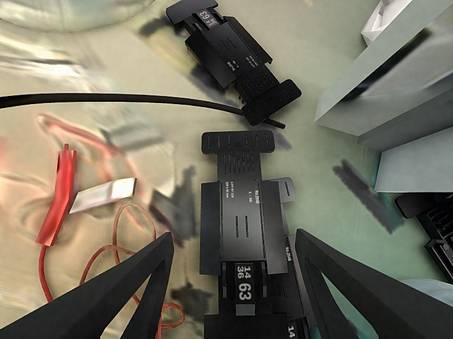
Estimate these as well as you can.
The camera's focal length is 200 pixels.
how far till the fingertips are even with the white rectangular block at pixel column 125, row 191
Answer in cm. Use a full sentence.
The forward offset of the white rectangular block at pixel column 125, row 191 from the gripper's fingertips along the tool axis is 2.4 centimetres.
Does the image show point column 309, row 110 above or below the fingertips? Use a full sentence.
In the image, point column 309, row 110 is above the fingertips.
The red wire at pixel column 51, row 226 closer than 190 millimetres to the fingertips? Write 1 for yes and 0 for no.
1
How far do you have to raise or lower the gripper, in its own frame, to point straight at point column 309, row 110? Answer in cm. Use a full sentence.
The gripper's vertical error to point column 309, row 110, expressed in its own frame, is 6.3 centimetres up.
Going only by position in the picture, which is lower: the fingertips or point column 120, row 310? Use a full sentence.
Point column 120, row 310 is lower in the picture.
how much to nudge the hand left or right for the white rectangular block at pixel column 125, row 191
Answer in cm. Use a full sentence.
The lateral shift required before the jaws line up with the white rectangular block at pixel column 125, row 191 is 7.1 centimetres left.
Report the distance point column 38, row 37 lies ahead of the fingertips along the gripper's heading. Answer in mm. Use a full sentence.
For the fingertips to be even with point column 38, row 37, the arm must advance 92 millimetres.
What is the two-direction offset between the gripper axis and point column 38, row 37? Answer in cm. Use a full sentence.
The in-plane displacement from the gripper axis to point column 38, row 37 amounts to 15.4 centimetres left and 11.7 centimetres up.
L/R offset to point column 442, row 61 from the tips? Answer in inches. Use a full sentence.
The lateral offset of point column 442, row 61 from the gripper fingertips is 3.7 inches right.
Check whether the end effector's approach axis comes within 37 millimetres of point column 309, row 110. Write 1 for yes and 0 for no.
0
